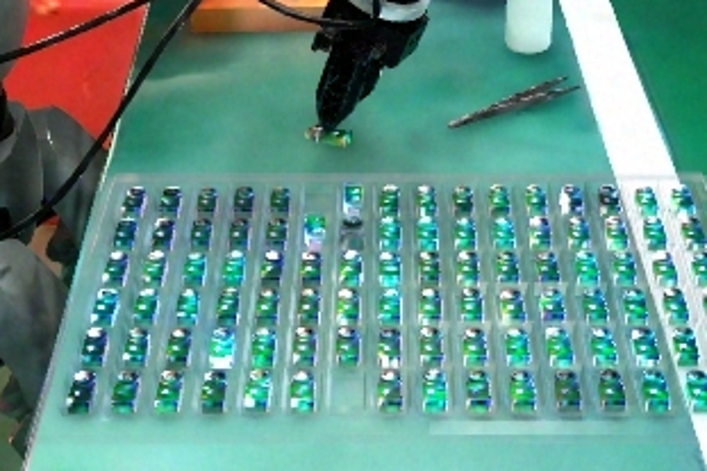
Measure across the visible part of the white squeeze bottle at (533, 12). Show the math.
Real size ≈ 3.5 cm
Edges: (507, 11), (552, 13)
Size in pixels = √((552 - 507)² + (13 - 11)²) = 45 px
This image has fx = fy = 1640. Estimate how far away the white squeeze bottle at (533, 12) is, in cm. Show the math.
Distance from the camera = focal length · real size / size in pixels = 1640 · 3.5 / 45 = 127.6 cm
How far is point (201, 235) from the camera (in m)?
1.03
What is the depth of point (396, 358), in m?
0.92
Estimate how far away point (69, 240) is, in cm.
144.0
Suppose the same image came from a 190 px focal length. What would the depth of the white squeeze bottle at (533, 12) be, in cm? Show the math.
Distance from the camera = focal length · real size / size in pixels = 190 · 3.5 / 45 = 14.8 cm
